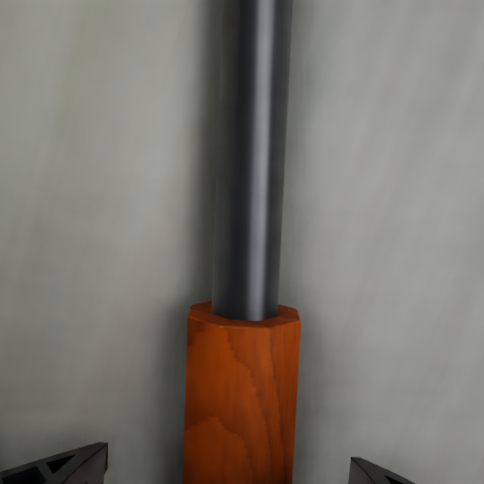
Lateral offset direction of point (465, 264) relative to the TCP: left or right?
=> right
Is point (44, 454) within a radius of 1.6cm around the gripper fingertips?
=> no
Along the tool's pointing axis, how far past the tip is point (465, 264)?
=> 1.4cm
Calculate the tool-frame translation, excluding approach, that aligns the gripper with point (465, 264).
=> 3.8cm right, then 2.9cm up
